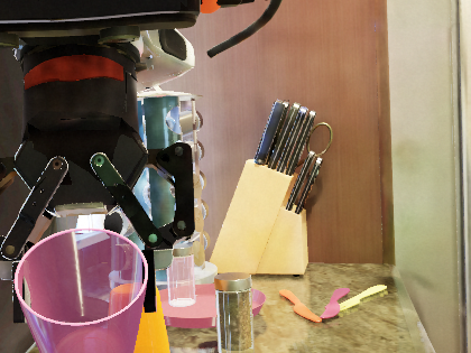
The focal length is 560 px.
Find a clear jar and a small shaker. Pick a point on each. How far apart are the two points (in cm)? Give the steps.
Clear jar: pixel (186, 298), depth ≈ 85.1 cm
Small shaker: pixel (232, 310), depth ≈ 63.3 cm
Difference in the image plane ≈ 5.9 cm
Depth difference = 85.1 - 63.3 = 21.8 cm
Straight-line distance = sqrt(difference in the image plane^2 + depth difference^2) = sqrt(5.9^2 + 21.8^2) = 22.6 cm
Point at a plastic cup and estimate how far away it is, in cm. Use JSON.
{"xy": [79, 271], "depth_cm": 37.0}
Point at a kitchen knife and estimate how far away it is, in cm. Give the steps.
Pixel: (280, 149)
Edge pixels: (270, 169), (297, 103)
Span in the image = sqrt((297 - 270)^2 + (169 - 103)^2) = 71 px
Actual span ≈ 12.7 cm
Distance from the camera = focal length * actual span / span in the image = 560 * 12.7 / 71 = 100.2 cm
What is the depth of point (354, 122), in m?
1.087
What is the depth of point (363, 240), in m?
1.099
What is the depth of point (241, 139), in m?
1.153
